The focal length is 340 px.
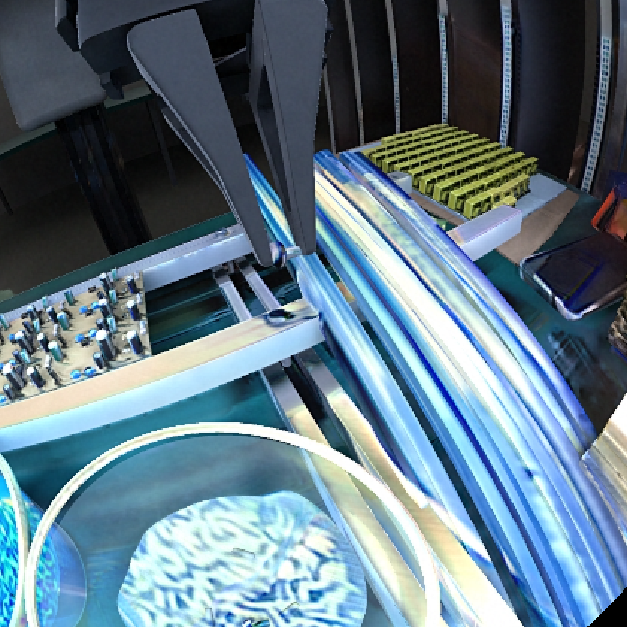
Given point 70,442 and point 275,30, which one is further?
point 70,442

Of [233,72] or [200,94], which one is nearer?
[200,94]

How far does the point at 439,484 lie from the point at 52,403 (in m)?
0.186

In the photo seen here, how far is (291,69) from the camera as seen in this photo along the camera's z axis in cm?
7.4

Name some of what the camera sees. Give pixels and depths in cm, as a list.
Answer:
- beige circuit board panel (85, 339): 17.8 cm
- plastic tube (362, 351): 15.5 cm
- metal rail (32, 417): 13.2 cm

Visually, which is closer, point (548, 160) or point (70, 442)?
point (70, 442)

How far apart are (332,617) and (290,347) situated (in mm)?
139

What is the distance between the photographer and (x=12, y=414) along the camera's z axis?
0.132 m

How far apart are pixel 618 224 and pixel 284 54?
43.3 cm

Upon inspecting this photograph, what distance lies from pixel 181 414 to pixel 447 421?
0.172 meters

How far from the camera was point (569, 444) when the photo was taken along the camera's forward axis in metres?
0.126

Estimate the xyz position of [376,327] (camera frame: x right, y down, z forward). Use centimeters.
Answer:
(3.2, 0.7, 17.0)

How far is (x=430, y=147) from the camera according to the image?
0.451m

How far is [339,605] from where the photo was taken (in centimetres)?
11.7

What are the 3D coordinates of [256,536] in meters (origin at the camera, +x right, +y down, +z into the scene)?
(-0.022, 0.111, 0.144)

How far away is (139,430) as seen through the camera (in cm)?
21.2

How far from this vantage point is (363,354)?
6.07 inches

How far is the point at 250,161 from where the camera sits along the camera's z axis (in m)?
0.231
